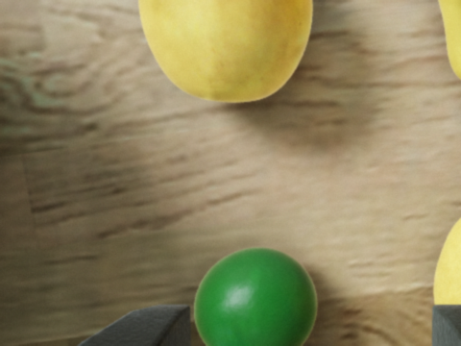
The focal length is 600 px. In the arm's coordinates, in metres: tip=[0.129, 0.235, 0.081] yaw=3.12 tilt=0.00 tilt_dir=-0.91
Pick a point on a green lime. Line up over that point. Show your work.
Green lime: at (239, 294)
Going straight down, the gripper lands at: (310, 243)
Offset right in the picture ~ -0.032 m
Offset up in the picture ~ -0.012 m
Picture right, in the arm's axes = (cos(yaw), sin(yaw)) = (cos(3.12), sin(3.12)) = (-1.000, 0.022)
Picture up, in the arm's axes = (-sin(yaw), cos(yaw)) = (-0.022, -1.000)
Move = offset right * picture right + offset up * picture up = -0.032 * (-1.000, 0.022) + (-0.012) * (-0.022, -1.000) = (0.032, 0.011) m
New position = tip + move = (0.129, 0.235) + (0.032, 0.011) = (0.161, 0.246) m
Distance to move = sqrt(0.032**2 + 0.011**2) = 0.034 m
Lined up before the move (within 0.02 m)? 0.034 >= 0.02, so no
